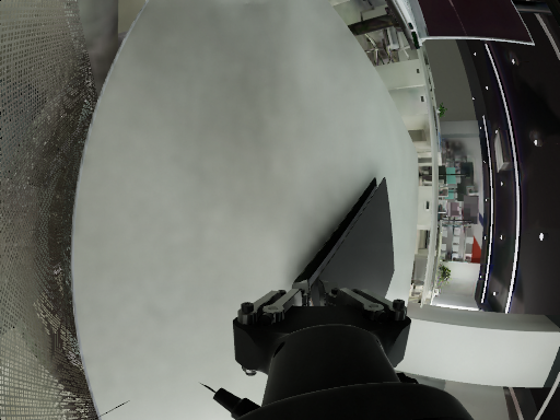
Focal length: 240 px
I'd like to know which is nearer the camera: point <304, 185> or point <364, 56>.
point <304, 185>

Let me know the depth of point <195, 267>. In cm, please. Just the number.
15.6

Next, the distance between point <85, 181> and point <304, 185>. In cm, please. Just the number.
20.5

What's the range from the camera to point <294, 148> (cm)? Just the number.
24.2

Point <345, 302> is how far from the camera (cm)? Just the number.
13.6

